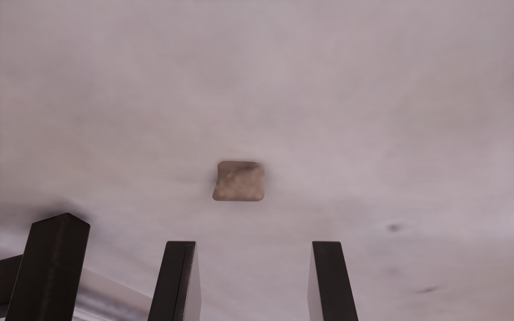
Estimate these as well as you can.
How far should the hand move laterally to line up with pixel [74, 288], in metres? Left by 0.057 metres.
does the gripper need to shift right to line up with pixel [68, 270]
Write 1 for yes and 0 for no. 0
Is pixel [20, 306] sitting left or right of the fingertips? Left.
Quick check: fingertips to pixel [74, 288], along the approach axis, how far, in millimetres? About 21 millimetres.
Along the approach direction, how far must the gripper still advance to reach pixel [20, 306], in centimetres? About 1.1 centimetres.
